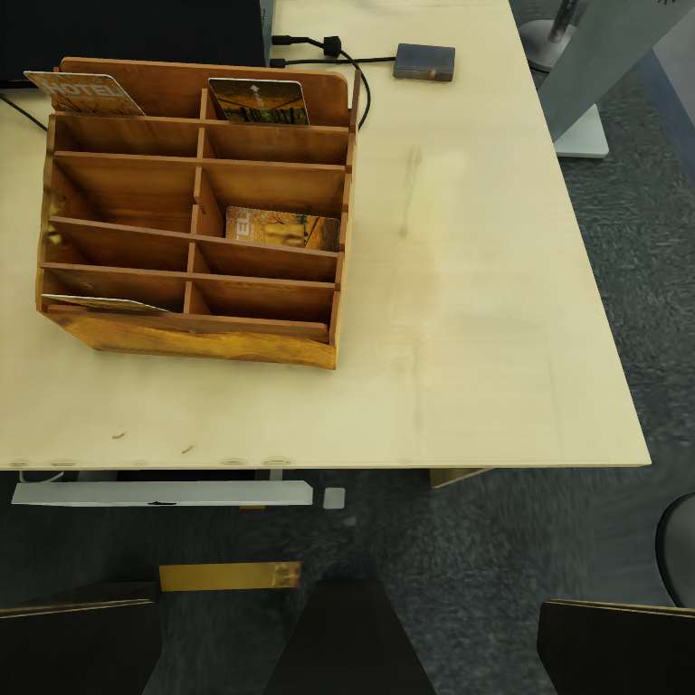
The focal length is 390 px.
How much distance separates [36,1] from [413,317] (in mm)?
502

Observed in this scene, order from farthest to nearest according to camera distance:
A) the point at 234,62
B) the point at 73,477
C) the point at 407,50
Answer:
the point at 407,50 > the point at 234,62 > the point at 73,477

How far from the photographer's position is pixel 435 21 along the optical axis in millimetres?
506

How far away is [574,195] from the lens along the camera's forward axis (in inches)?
53.67

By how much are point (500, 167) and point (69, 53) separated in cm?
47.5

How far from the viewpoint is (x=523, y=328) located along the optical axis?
0.328 m

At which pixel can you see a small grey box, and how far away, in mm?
[427,57], 457 mm

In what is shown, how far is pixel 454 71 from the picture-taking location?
1.524 ft

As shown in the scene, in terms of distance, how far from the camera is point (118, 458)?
0.286 meters

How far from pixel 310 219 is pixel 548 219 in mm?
238

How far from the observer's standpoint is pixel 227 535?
0.928 meters

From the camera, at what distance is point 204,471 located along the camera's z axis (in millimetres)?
360

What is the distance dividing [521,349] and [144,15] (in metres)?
0.503

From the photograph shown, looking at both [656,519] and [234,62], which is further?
[656,519]

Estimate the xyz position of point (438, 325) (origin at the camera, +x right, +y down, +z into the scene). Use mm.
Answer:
(77, -19, 329)

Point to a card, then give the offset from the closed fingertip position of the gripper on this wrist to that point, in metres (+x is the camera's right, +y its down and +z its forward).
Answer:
(232, 92), offset (-0.069, -0.206, 0.155)

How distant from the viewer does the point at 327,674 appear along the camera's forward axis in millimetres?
352

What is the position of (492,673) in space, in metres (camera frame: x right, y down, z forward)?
(0.307, 0.689, 0.824)

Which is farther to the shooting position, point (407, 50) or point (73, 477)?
point (407, 50)
